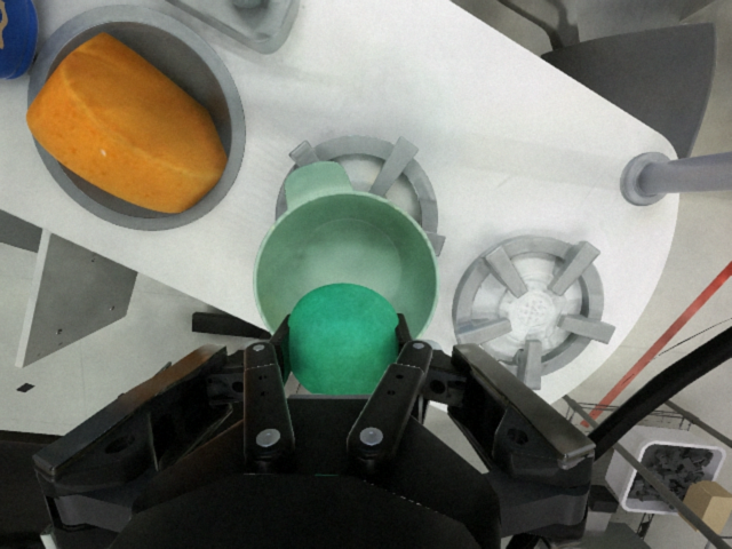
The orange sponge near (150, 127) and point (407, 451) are 10.2 in apart.
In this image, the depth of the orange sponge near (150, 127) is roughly 8.7 in.
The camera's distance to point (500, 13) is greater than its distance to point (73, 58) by 31.6 in.
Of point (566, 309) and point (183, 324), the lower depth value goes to point (566, 309).
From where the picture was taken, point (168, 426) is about 4.2 in away.
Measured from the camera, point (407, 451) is 3.2 in away.
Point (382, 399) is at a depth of 3.6 in.
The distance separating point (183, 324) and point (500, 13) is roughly 59.7 in.
